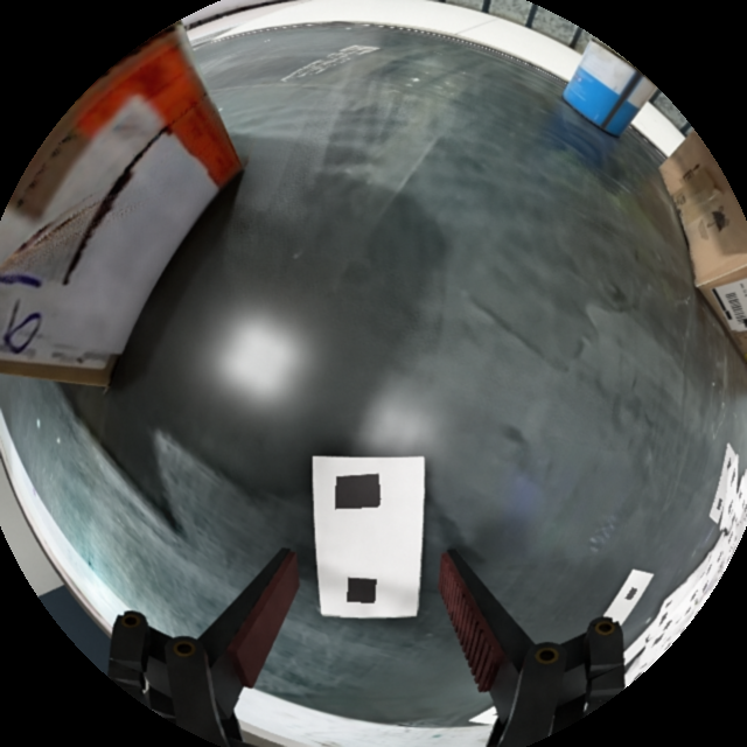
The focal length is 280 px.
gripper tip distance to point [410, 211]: 195 millimetres
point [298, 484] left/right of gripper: left
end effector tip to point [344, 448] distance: 62 millimetres
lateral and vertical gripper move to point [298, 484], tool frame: left: 34 millimetres and up: 42 millimetres
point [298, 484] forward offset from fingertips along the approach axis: 6 millimetres
